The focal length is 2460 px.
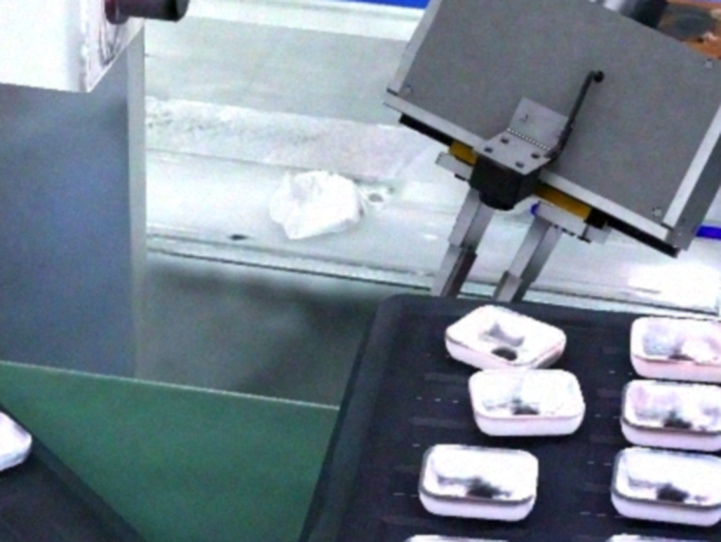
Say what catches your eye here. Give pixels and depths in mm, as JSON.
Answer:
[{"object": "white tissue scrap", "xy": [314, 199], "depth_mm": 1287}, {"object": "white component", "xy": [674, 342], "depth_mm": 1009}]

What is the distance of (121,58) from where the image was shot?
1.186 meters

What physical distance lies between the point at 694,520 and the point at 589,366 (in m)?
0.120

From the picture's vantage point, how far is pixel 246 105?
4.435 feet

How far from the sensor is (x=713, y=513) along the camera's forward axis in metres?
0.890

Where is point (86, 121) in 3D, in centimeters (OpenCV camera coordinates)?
(-13.5, -7.3, 120.6)

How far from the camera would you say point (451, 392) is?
97.9 centimetres

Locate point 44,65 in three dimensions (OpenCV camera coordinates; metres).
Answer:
(-0.141, -0.092, 1.096)

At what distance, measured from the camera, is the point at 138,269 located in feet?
4.114

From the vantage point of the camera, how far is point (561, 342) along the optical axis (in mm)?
991

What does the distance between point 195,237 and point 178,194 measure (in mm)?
51

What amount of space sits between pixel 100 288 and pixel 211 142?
0.482ft

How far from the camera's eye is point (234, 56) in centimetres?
141.0

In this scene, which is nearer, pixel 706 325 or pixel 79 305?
pixel 706 325

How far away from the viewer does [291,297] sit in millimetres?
1259

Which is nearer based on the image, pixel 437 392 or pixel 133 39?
pixel 437 392

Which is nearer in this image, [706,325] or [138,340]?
[706,325]

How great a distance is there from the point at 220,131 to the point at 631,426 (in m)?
0.478
